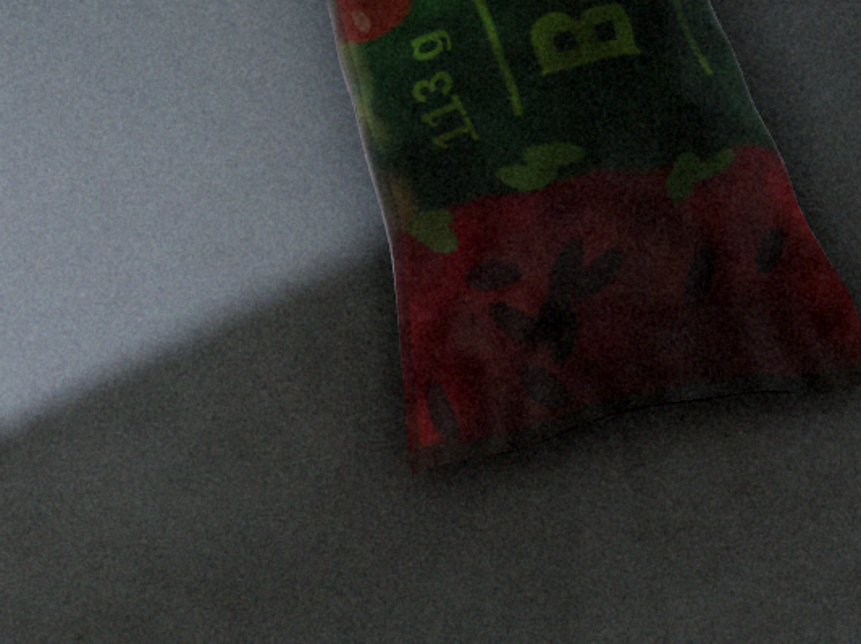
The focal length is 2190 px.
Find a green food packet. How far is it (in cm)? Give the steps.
Position in the image: (559, 139)
Edge pixels: (386, 233), (783, 161)
Apparent size = √((783 - 386)² + (233 - 161)²) = 403 px
Physical size ≈ 6.2 cm
Depth = focal length × physical size / apparent size = 2190 × 6.2 / 403 = 33.7 cm
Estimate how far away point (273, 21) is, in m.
0.365
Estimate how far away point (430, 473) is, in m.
0.325
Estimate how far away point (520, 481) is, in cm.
32.4
